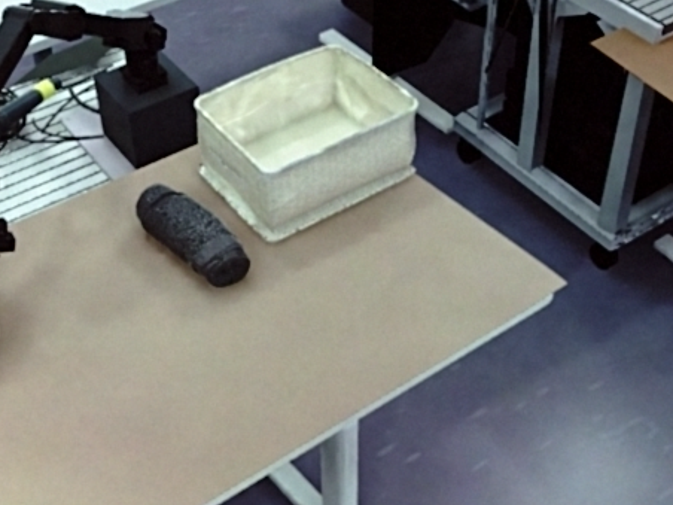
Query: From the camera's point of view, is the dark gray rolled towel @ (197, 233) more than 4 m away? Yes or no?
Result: no
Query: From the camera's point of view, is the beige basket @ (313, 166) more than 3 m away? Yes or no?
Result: no
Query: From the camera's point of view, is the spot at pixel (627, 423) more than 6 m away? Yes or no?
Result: no
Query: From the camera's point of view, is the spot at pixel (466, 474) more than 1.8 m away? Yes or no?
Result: yes
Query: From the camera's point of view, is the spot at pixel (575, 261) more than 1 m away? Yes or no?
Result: yes
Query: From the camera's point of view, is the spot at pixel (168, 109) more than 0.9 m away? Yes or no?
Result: yes
